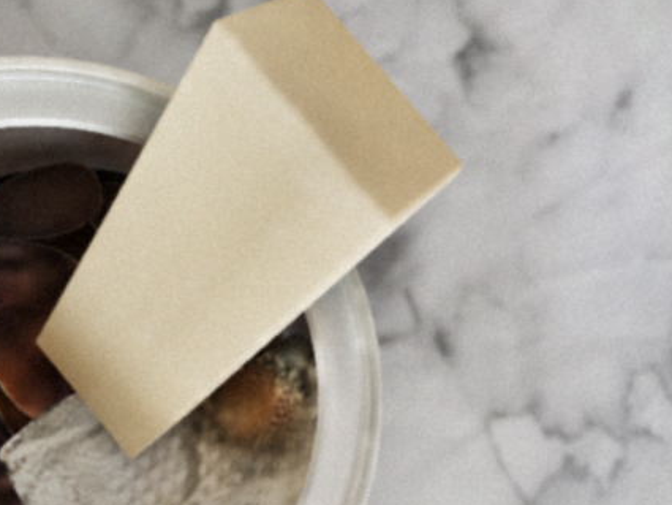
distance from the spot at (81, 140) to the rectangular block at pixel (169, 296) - 4.9 centimetres.
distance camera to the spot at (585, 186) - 18.4 centimetres.
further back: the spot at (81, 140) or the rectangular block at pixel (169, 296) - The spot at (81, 140).
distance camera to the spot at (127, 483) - 12.8 centimetres.
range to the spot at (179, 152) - 8.2 centimetres.
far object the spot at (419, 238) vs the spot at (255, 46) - The spot at (419, 238).
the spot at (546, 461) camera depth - 17.5 centimetres.
